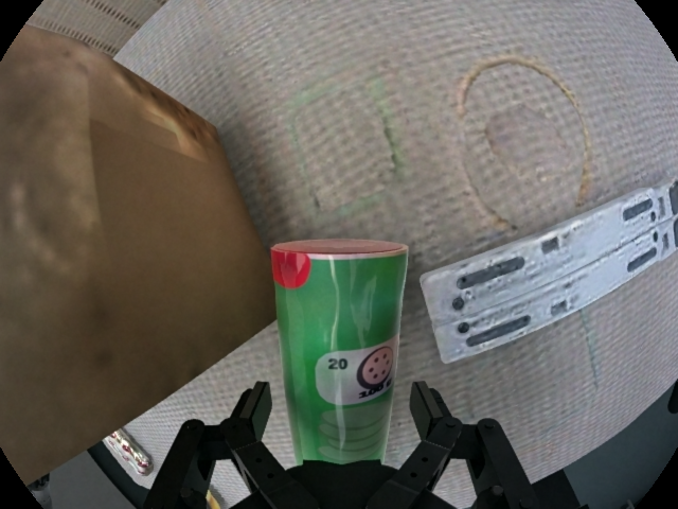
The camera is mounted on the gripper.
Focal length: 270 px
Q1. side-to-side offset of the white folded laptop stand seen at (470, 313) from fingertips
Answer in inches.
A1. My estimate is 3.2 inches right.

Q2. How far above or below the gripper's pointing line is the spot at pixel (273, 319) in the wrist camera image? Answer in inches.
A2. About 1.7 inches up.

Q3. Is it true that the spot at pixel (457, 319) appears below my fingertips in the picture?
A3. No.

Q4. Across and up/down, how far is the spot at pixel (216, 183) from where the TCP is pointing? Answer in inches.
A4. Translate 3.1 inches left and 5.0 inches up.

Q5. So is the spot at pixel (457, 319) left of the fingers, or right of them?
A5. It's right for the spot at pixel (457, 319).

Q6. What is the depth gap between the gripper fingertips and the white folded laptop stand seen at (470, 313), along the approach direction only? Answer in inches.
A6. Around 0.2 inches forward.

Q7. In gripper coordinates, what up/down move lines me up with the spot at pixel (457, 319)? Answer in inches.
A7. Move 1.7 inches up.

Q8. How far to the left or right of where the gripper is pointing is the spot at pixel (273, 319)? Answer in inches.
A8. It comes to 1.6 inches left.

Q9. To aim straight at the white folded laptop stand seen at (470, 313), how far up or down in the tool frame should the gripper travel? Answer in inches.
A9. 1.9 inches up in the tool frame.

